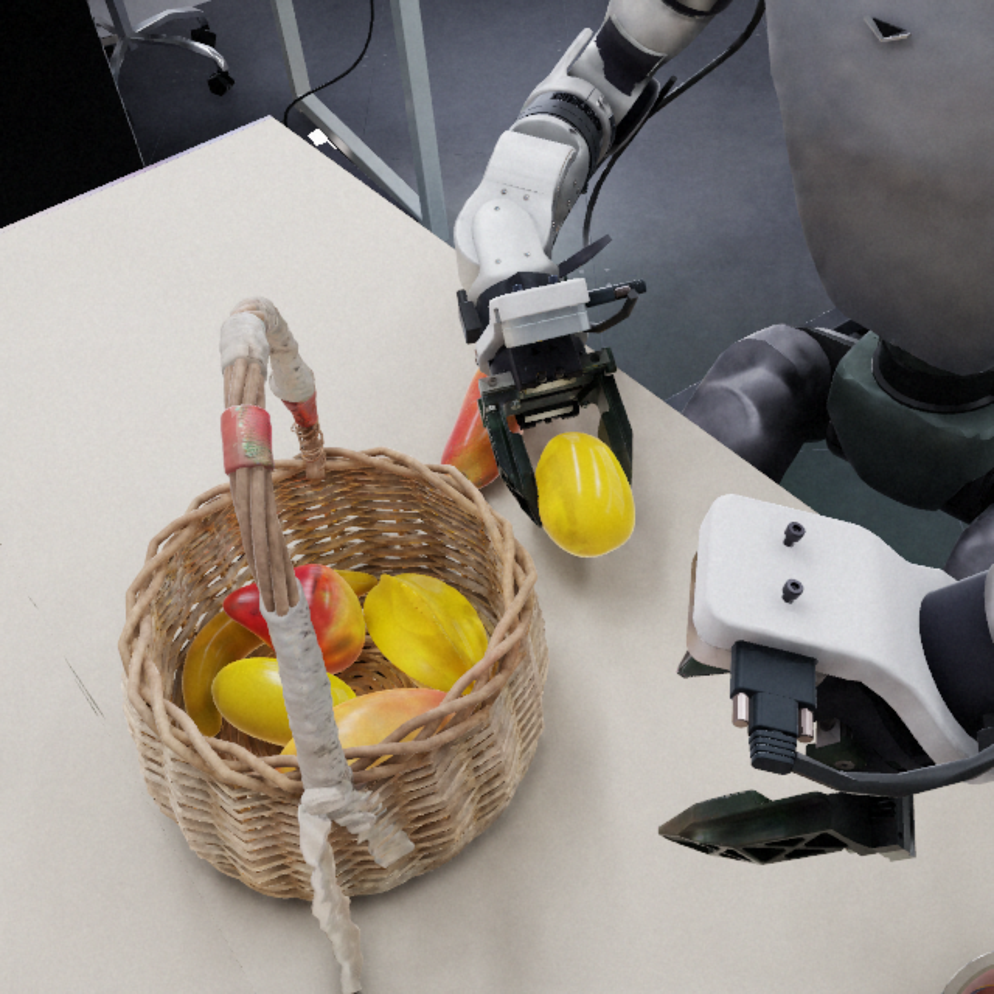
I'm about to grab the yellow fruit at pixel (569, 486). How wide is it?
(A) 3 cm
(B) 5 cm
B
What does the yellow fruit at pixel (569, 486) measure lengthwise?
(A) 15 cm
(B) 7 cm
(C) 32 cm
B
i need the depth for the yellow fruit at pixel (569, 486)
(A) 58 cm
(B) 278 cm
(C) 127 cm
(D) 608 cm
A
